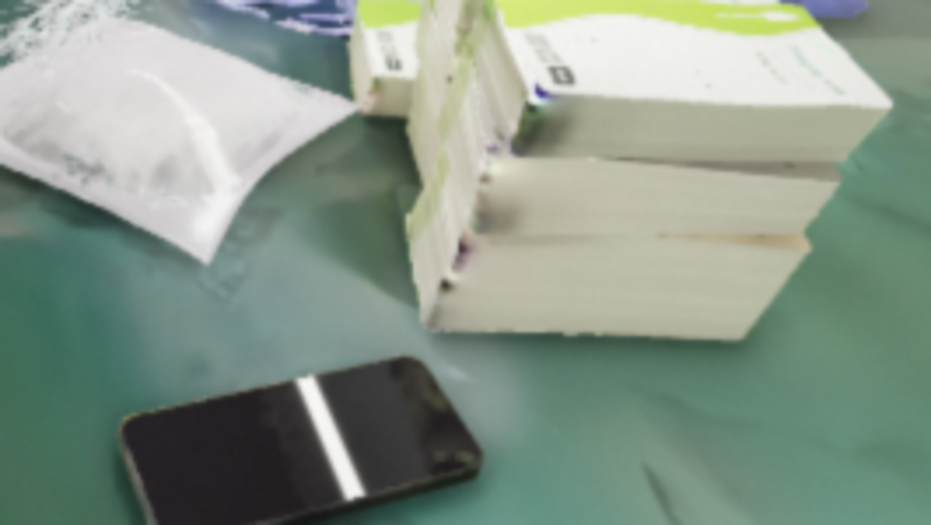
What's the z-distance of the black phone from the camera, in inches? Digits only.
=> 22.1
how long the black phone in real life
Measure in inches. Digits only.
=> 6.2
